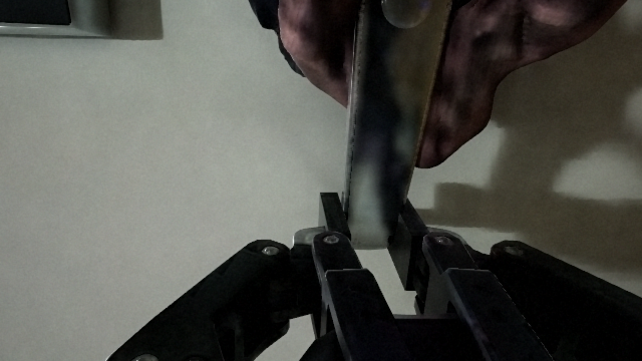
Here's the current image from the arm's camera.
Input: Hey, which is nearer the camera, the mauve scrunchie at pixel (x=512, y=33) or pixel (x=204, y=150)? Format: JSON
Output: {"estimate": "mauve scrunchie at pixel (x=512, y=33)"}
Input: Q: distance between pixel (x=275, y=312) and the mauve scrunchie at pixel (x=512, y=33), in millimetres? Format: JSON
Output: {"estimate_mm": 106}
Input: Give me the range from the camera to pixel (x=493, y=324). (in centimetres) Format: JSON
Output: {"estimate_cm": 8.8}
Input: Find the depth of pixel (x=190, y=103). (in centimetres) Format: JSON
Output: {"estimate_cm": 18.8}
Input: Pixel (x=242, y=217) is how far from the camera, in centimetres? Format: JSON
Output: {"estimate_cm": 21.7}
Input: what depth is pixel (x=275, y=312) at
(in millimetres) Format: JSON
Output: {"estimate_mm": 119}
